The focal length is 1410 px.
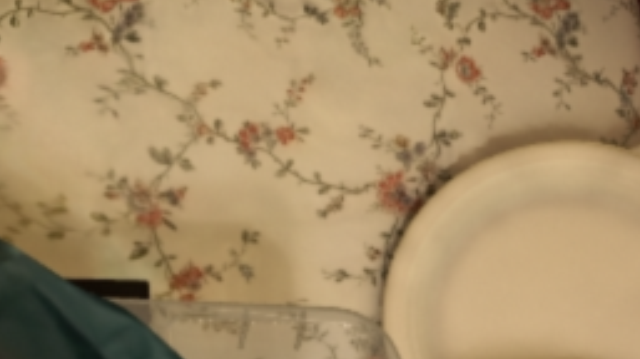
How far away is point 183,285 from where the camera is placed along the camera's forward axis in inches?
38.01

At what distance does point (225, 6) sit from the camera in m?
1.05

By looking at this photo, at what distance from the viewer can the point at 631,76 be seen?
1.14m

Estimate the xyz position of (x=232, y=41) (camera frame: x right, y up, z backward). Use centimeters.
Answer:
(-6.4, 10.2, -104.4)

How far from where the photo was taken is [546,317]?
982mm

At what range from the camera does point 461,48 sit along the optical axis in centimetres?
109.5

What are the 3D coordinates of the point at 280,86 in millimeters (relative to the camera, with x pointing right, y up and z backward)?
(-29, 68, -1038)

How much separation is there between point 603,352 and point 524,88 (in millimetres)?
232

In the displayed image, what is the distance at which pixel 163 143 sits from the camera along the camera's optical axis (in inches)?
39.15

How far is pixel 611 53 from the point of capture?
1146 mm

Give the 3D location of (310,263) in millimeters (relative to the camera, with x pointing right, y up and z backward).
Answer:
(-7, -59, -994)

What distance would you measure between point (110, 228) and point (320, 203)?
0.15 m

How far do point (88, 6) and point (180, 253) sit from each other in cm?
19.6

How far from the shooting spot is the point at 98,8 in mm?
1023

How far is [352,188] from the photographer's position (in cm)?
102.3
